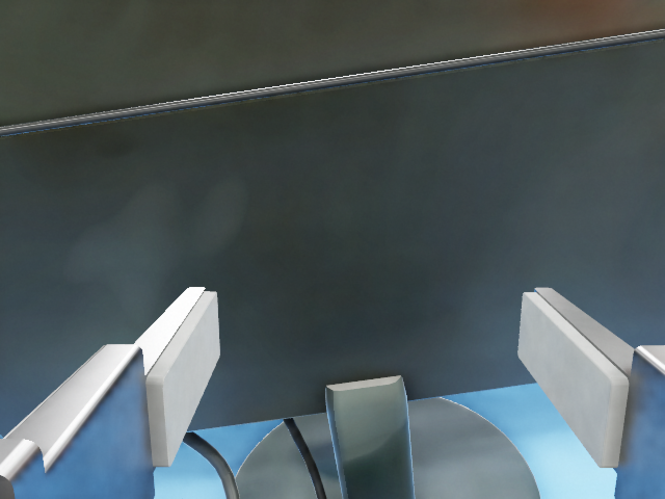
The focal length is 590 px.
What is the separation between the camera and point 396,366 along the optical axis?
235mm

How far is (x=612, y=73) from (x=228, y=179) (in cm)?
11.1

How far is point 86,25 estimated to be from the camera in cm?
14.9

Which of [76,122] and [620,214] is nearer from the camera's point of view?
[76,122]

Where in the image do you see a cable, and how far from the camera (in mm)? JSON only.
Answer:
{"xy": [230, 490], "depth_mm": 282}

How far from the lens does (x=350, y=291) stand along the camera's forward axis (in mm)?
205

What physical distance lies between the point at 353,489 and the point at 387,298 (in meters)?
0.101

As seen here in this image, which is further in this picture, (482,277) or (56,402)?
(482,277)

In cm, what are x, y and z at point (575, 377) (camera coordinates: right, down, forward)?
(4.7, 2.5, 11.4)

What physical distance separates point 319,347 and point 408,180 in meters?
0.080

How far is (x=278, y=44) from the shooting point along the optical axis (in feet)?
0.499

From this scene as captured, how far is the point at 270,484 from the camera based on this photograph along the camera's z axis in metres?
0.326

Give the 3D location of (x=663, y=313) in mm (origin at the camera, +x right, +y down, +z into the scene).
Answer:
(128, 25, 227)

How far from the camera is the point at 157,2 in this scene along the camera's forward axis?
147 millimetres

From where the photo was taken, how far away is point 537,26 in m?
0.153

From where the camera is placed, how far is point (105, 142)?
0.526 ft

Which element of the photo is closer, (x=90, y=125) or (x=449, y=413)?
(x=90, y=125)

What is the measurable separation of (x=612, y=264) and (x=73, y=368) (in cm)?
20.0
